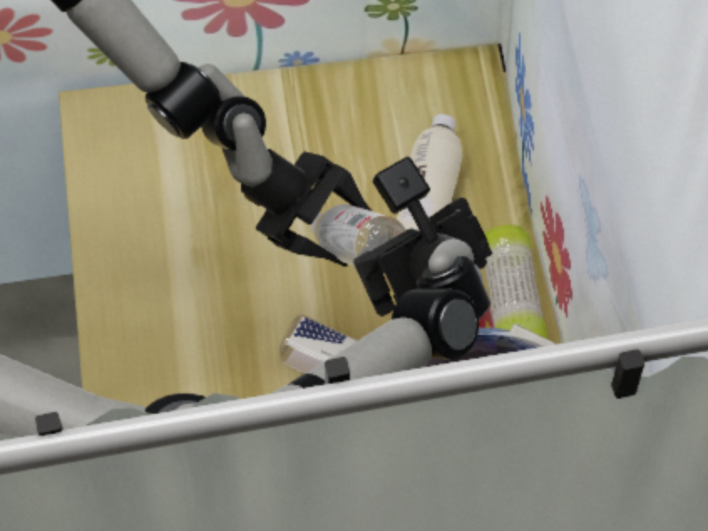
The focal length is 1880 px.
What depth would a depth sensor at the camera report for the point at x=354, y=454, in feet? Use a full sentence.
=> Along the camera's viewing axis, the point at x=354, y=454 is 4.1 ft out.
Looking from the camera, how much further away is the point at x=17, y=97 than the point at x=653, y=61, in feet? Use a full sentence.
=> How much farther the point at x=17, y=97 is than the point at x=653, y=61 from the camera: 3.3 ft.
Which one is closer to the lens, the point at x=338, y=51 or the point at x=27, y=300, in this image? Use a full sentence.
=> When the point at x=338, y=51 and the point at x=27, y=300 are compared by distance to the camera, the closer is the point at x=338, y=51.
